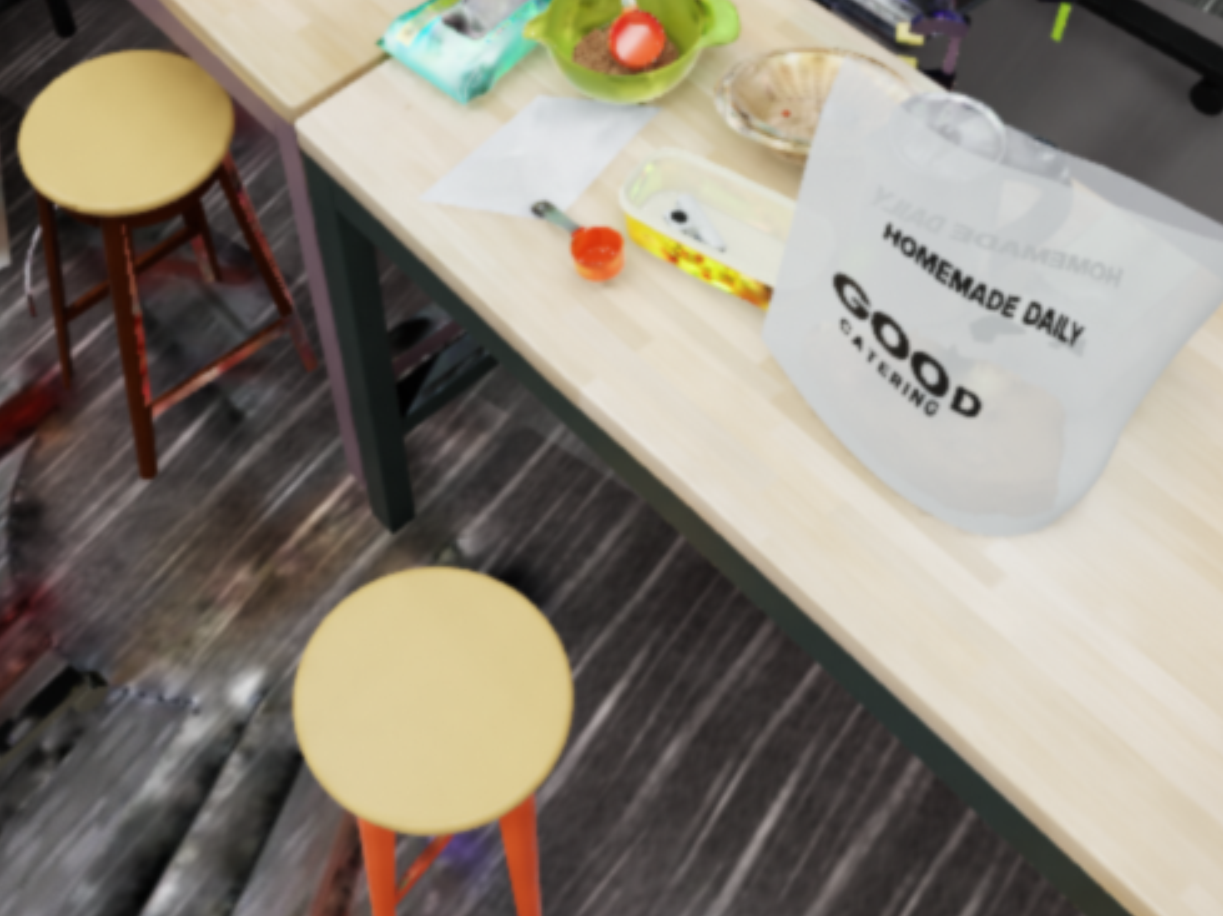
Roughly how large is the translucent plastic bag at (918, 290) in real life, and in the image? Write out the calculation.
Physical span ~ 34.6 cm
Opposite edges: (791, 227), (1140, 401)
Apparent span = sqrt((1140 - 791)**2 + (401 - 227)**2) = 390 px
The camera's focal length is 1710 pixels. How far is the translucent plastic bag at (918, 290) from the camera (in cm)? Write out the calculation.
Distance = focal length * physical span / apparent span = 1710 * 34.6 / 390 = 151.7 cm
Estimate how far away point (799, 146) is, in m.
1.865
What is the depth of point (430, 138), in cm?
202.1
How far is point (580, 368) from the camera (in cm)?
180.5
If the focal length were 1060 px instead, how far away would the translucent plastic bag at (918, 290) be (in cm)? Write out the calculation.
Distance = focal length * physical span / apparent span = 1060 * 34.6 / 390 = 94.0 cm
